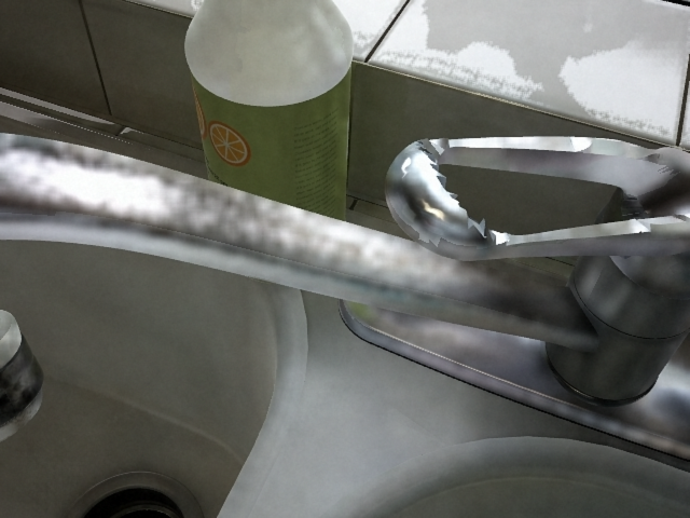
viewer distance to the surface at column 419, row 432 - 31.4 cm
deeper of the surface at column 297, row 83 and the surface at column 502, row 50 - the surface at column 502, row 50
farther one between the surface at column 113, row 300 and the surface at column 493, row 220 - the surface at column 113, row 300
more distant of the surface at column 266, row 79 / the surface at column 90, row 49 - the surface at column 90, row 49
